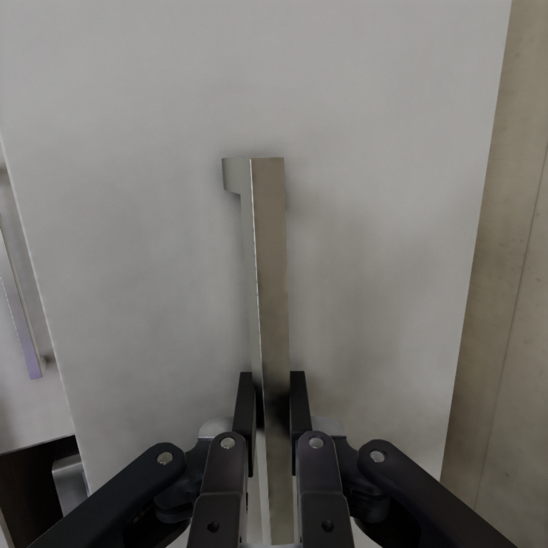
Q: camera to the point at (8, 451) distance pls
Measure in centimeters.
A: 47 centimeters
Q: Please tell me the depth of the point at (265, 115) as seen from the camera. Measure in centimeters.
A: 14 centimeters
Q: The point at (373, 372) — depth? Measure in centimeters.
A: 20 centimeters
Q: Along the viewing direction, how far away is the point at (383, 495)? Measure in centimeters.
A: 11 centimeters
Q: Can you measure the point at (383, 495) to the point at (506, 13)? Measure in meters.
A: 0.22 meters
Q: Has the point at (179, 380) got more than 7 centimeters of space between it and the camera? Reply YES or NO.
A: YES
